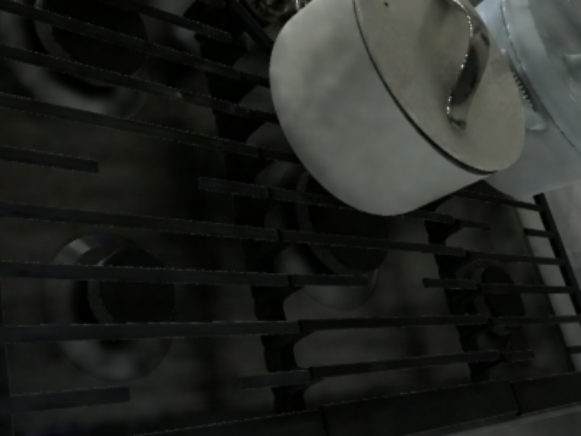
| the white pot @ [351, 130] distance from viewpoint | 52.5 cm |
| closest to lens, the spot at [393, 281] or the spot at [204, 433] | the spot at [204, 433] |
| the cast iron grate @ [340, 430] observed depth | 49.8 cm |
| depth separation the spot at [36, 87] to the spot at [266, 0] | 15.7 cm |
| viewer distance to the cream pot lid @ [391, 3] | 53.9 cm |
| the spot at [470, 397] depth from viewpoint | 63.0 cm |
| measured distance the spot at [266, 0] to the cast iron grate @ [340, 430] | 38.8 cm |
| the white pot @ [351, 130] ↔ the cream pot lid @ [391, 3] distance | 10.3 cm |
